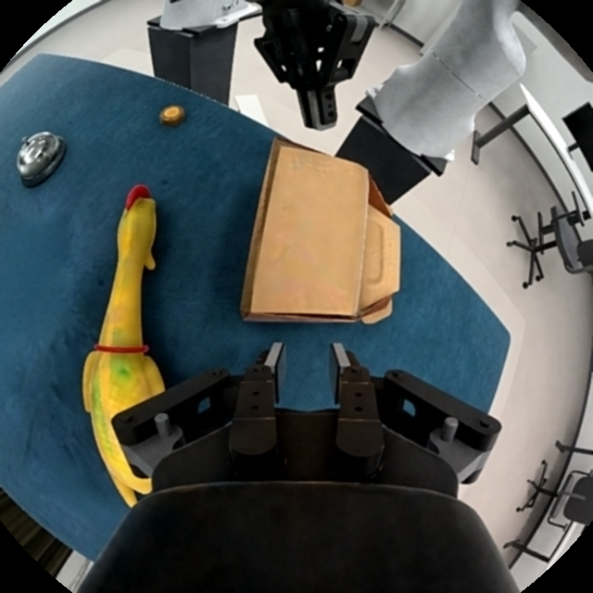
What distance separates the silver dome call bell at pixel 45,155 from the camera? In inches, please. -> About 6.4 in
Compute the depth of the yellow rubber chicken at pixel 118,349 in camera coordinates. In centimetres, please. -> About 15.0 cm
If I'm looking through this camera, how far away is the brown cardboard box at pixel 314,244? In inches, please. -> About 6.3 in
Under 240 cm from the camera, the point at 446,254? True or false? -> True
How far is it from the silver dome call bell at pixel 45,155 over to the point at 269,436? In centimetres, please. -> About 36.9 cm
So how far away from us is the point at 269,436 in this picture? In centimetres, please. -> About 5.7 cm
